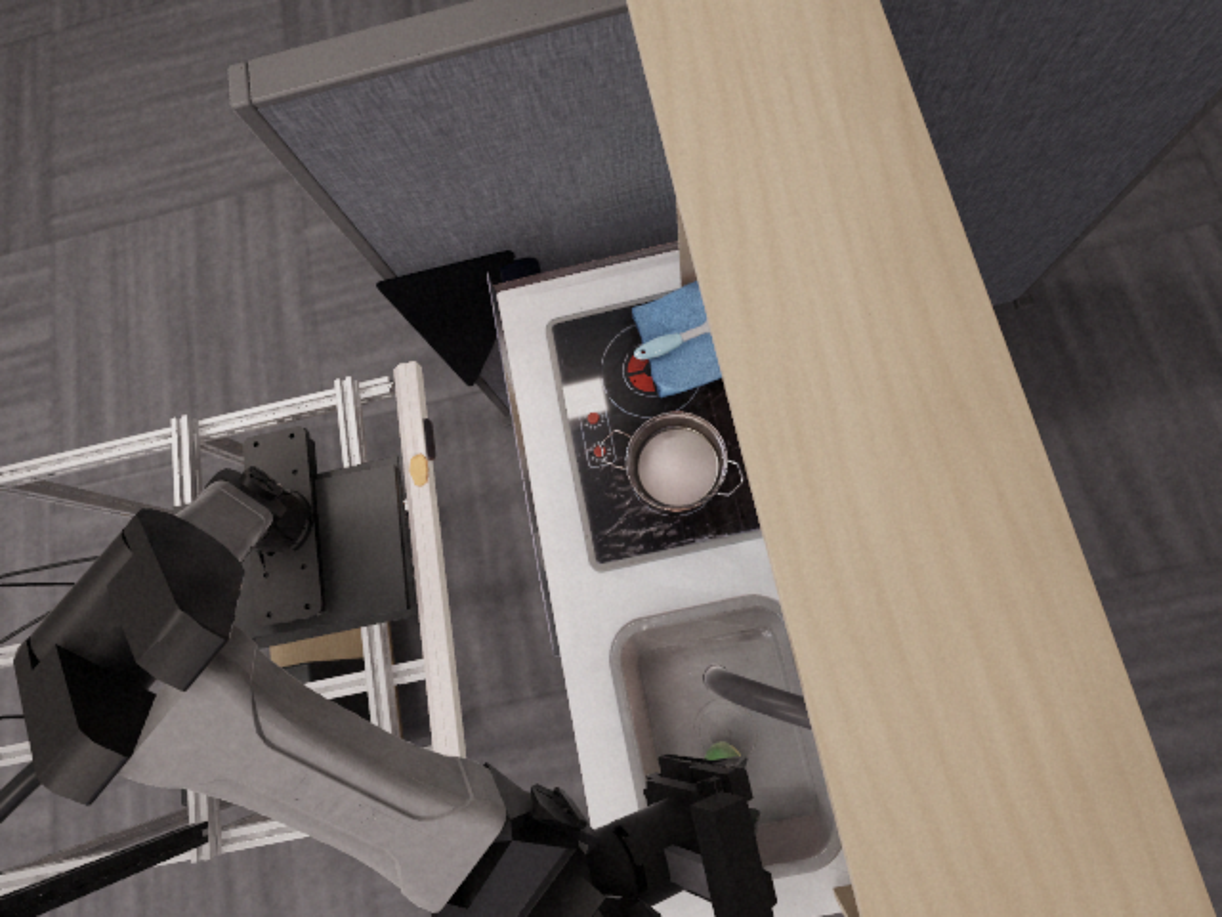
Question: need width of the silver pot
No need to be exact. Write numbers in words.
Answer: four inches

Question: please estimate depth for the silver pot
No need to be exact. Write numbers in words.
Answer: twenty-nine inches

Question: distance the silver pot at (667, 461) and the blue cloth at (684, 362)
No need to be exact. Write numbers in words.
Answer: four inches

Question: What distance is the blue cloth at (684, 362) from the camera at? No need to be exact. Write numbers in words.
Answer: thirty inches

